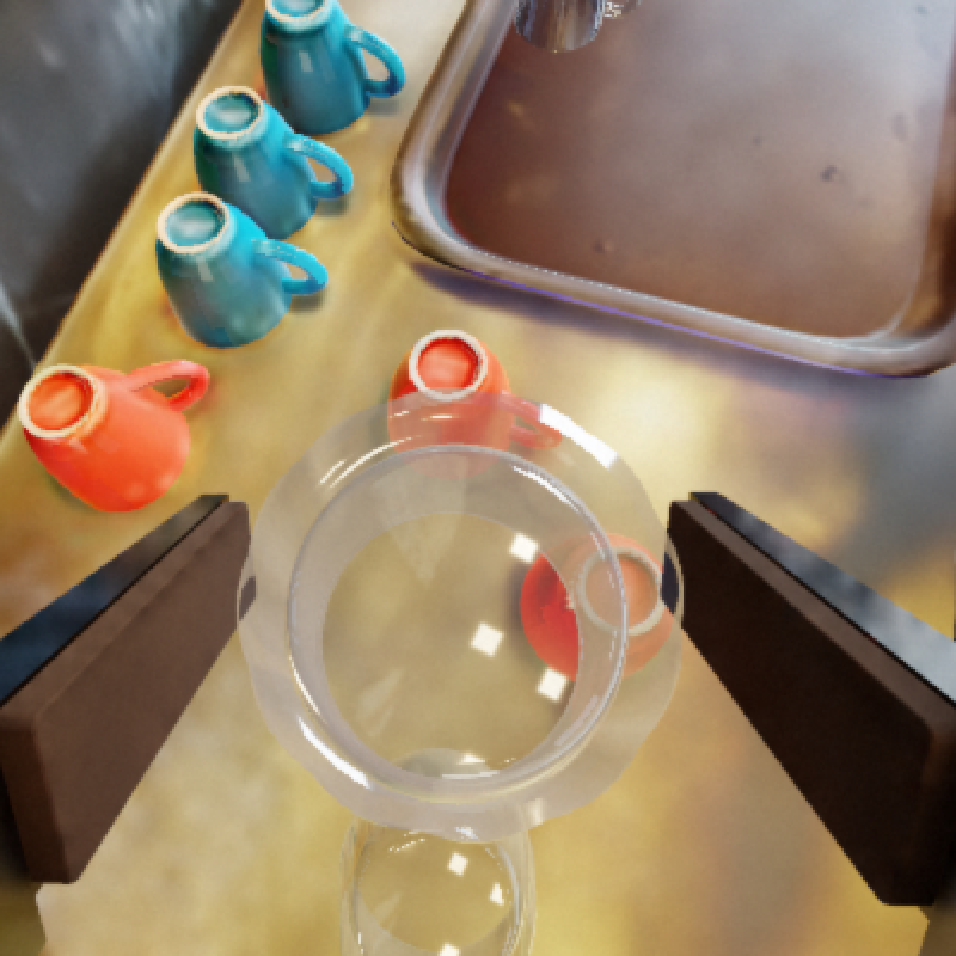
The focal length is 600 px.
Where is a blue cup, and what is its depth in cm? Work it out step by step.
Position in the image: (240, 283)
Opposite edges: (158, 238), (284, 316)
Span in pixels = sqrt((284 - 158)**2 + (316 - 238)**2) = 148 px
True span ~ 7.1 cm
Depth = focal length * true span / span in pixels = 600 * 7.1 / 148 = 28.8 cm
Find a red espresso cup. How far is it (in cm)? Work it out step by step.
Position in the image: (120, 436)
Opposite edges: (112, 370), (118, 511)
Span in pixels = sqrt((118 - 112)**2 + (511 - 370)**2) = 141 px
True span ~ 6.7 cm
Depth = focal length * true span / span in pixels = 600 * 6.7 / 141 = 28.5 cm
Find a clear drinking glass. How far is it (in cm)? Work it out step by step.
Position in the image: (429, 653)
Opposite edges: (303, 454), (623, 774)
Span in pixels = sqrt((623 - 303)**2 + (774 - 454)**2) = 453 px
True span ~ 5.5 cm
Depth = focal length * true span / span in pixels = 600 * 5.5 / 453 = 7.3 cm
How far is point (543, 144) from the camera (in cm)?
35.0
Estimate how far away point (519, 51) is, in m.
0.374
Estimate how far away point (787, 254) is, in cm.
32.0
